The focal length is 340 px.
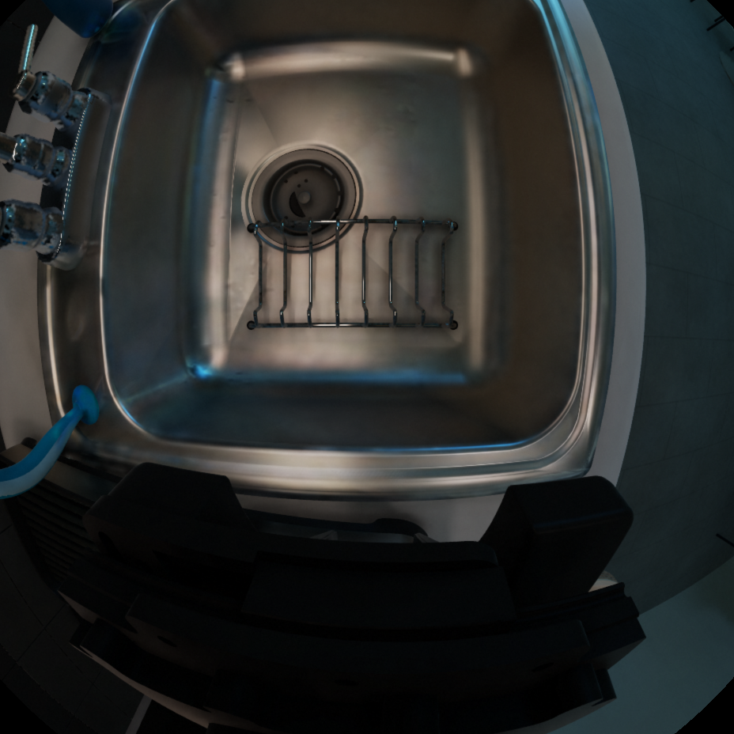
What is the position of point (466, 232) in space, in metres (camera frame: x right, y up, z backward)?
(0.100, 0.135, -0.311)

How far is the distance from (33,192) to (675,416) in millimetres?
2099

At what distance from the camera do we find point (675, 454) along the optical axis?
46.82 inches

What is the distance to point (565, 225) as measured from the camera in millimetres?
202

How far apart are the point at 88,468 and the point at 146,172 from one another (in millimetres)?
255

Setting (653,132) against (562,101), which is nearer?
(562,101)

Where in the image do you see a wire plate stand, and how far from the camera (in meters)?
(250,228), 0.306 meters

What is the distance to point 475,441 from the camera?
22.1 cm

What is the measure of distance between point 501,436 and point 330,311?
19.8 centimetres

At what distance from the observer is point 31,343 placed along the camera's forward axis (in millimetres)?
201

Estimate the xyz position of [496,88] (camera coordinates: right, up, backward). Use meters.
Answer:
(0.139, 0.296, -0.255)

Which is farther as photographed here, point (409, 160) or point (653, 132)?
point (653, 132)

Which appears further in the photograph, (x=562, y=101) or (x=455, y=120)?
(x=455, y=120)

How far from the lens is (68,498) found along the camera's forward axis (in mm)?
194

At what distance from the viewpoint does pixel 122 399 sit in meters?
0.213

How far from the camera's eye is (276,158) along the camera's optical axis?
30.1 centimetres

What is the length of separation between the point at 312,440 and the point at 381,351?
0.138 meters

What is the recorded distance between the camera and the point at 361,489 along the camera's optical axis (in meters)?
0.216
